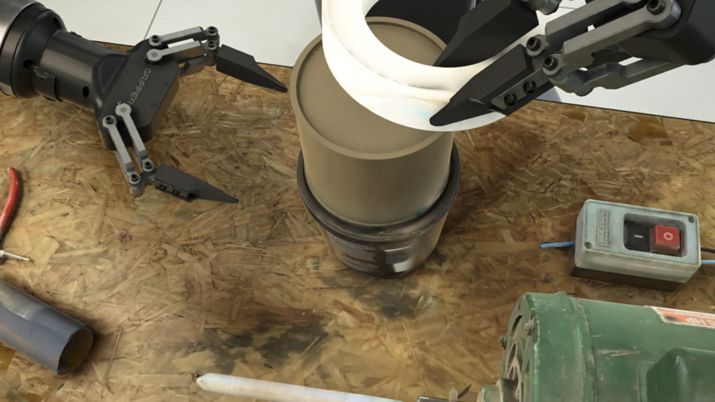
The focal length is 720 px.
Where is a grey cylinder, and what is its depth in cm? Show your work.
Location: (48, 334)
Opposite edges: (23, 354), (49, 306)
Apparent size = √((49 - 23)² + (354 - 306)²) = 55 px
Physical size ≈ 3.9 cm
Distance from the camera = focal length × physical size / apparent size = 720 × 3.9 / 55 = 51.1 cm
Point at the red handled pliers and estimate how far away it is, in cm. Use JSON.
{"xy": [10, 170], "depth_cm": 63.6}
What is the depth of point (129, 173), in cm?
50.1
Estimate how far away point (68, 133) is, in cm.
66.3
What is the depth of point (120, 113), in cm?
51.1
